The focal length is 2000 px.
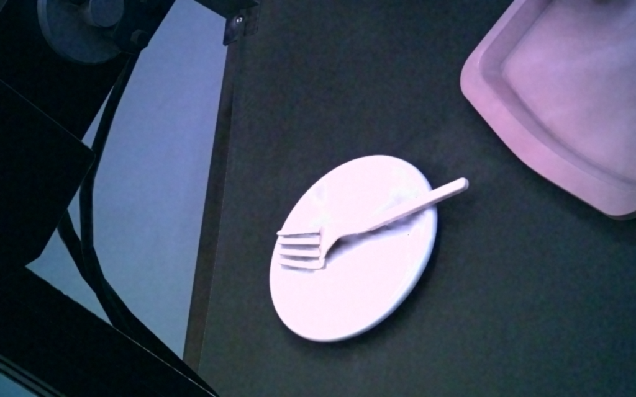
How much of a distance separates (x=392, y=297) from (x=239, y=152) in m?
0.170

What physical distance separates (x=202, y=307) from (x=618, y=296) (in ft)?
0.831

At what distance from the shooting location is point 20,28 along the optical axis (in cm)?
41.1

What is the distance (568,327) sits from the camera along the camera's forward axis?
0.885m

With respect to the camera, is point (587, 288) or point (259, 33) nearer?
point (587, 288)

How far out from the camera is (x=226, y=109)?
1100mm

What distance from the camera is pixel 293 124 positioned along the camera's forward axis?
3.472 feet

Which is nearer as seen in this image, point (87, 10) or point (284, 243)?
point (87, 10)

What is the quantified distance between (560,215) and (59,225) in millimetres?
430

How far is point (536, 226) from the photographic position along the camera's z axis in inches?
36.31

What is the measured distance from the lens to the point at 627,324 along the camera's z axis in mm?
866

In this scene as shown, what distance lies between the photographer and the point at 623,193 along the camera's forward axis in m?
0.882

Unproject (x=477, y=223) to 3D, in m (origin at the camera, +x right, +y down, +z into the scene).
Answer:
(0.075, 0.012, 0.946)

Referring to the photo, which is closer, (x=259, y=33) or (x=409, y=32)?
(x=409, y=32)

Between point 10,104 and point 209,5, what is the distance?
0.726 m

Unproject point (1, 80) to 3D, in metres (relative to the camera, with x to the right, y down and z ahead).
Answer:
(-0.064, -0.024, 0.407)

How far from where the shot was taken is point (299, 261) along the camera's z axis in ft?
3.267

